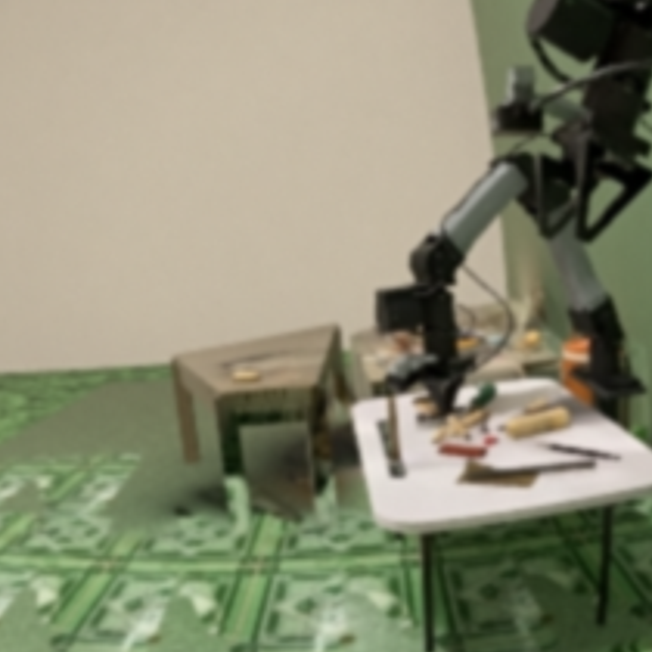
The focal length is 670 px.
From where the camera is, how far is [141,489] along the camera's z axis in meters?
1.602

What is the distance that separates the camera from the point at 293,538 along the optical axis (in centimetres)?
127.2

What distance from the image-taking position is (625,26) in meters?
0.520

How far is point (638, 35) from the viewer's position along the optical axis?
20.28 inches

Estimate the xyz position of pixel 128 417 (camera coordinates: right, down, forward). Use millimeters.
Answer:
(-701, 335, 2331)

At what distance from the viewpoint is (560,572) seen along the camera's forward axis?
1011 millimetres

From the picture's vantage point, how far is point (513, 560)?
3.545ft

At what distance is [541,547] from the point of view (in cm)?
110.7

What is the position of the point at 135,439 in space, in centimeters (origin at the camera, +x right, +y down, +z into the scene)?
(-59.7, 36.3, 204.8)

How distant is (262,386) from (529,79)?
88.3 centimetres

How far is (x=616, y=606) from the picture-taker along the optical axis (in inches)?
34.64

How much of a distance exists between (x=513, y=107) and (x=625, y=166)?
0.111 metres

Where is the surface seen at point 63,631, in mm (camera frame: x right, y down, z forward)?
(-408, 497, 947)

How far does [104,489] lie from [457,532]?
0.895 m

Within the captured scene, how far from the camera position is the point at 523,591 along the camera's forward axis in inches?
38.43
